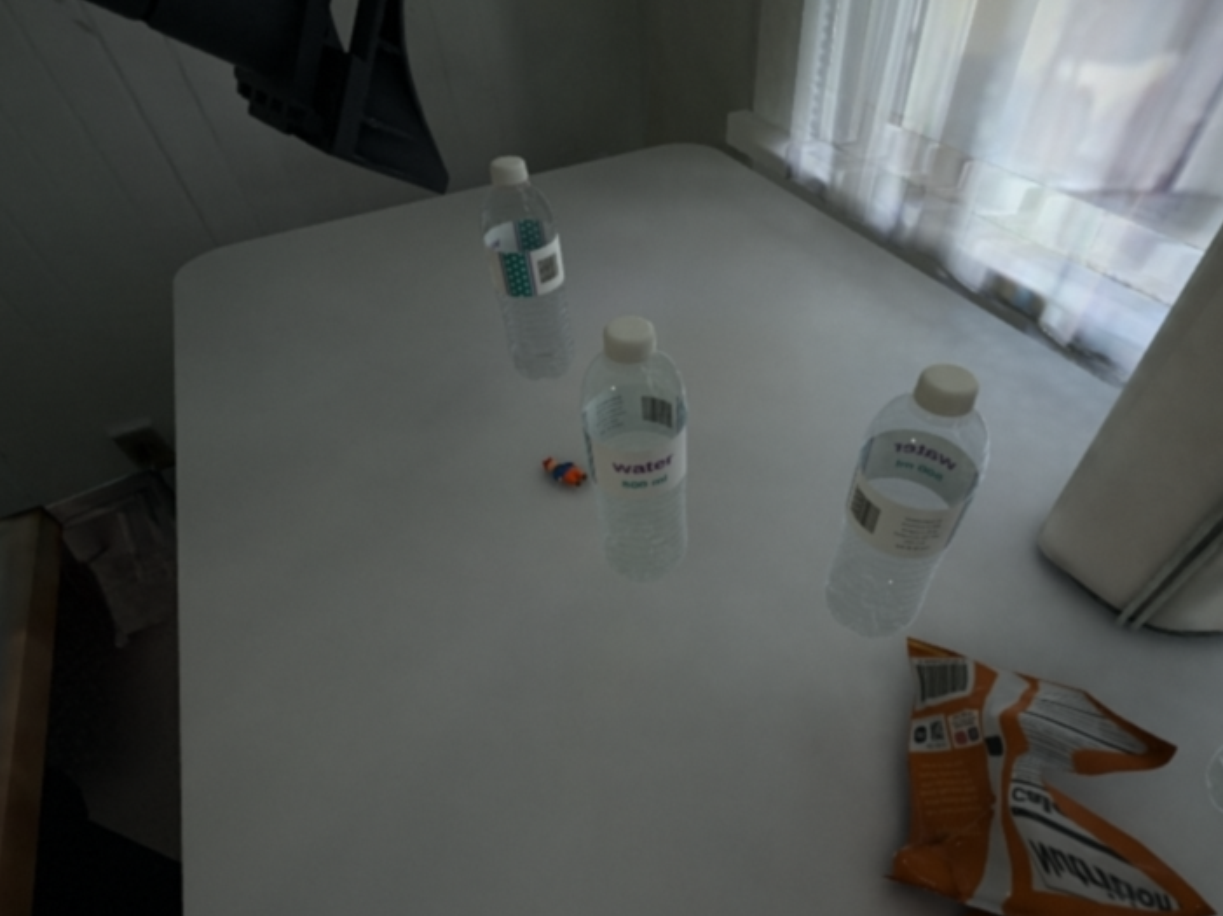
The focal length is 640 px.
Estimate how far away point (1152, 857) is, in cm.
29.3
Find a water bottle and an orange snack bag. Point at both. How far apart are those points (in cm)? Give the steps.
Water bottle: pixel (637, 512), depth ~ 40.5 cm
Orange snack bag: pixel (976, 806), depth ~ 32.8 cm
Gap across the image ~ 23.0 cm
Depth gap = 40.5 - 32.8 = 7.7 cm
Distance = sqrt(gap across the image**2 + depth gap**2) = sqrt(23.0**2 + 7.7**2) = 24.3 cm
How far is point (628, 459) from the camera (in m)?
0.372
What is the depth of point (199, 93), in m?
1.018
